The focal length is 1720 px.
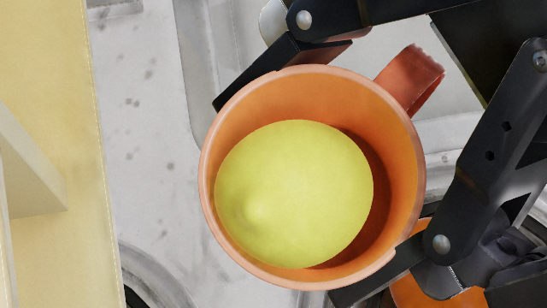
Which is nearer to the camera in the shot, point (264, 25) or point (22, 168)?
point (22, 168)

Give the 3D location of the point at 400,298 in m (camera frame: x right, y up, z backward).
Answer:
(0.049, -0.056, -0.664)

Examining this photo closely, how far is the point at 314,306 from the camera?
0.692 meters

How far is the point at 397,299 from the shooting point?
0.666 m

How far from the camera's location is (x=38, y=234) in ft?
1.523

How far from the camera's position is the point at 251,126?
0.459 meters

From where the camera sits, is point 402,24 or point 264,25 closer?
point 264,25

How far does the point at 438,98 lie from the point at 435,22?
0.376 metres

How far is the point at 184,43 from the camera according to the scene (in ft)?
2.388

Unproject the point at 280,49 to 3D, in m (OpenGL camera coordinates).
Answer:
(0.002, 0.027, -0.437)

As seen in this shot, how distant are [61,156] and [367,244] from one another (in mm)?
87

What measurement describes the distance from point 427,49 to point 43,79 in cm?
34.8

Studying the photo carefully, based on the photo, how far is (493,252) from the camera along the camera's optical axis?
41.8cm

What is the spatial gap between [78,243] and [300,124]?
0.241ft

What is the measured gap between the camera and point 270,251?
42.8cm

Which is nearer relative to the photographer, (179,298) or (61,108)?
(61,108)

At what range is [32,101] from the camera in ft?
1.548

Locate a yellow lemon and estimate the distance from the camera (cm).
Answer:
(296,180), 42.1 cm
